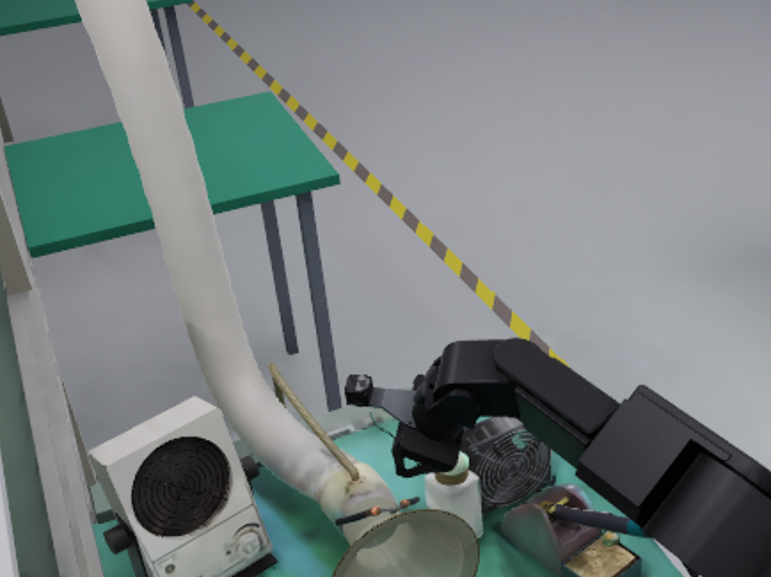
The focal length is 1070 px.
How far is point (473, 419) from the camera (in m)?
1.087
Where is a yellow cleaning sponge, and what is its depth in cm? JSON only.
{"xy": [596, 569], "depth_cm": 128.7}
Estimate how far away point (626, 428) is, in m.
0.958
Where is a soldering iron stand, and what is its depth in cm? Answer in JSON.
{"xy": [535, 531], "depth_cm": 132.2}
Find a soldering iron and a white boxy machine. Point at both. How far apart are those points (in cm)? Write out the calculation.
Soldering iron: pixel (603, 522), depth ≈ 124.8 cm
White boxy machine: pixel (198, 542), depth ≈ 126.5 cm
Gap in the image plane ≈ 47.9 cm
Depth gap = 126.5 − 124.8 = 1.7 cm
Total distance = √(gap in the image plane² + depth gap²) = √(47.9² + 1.7²) = 47.9 cm
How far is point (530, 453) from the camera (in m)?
1.440
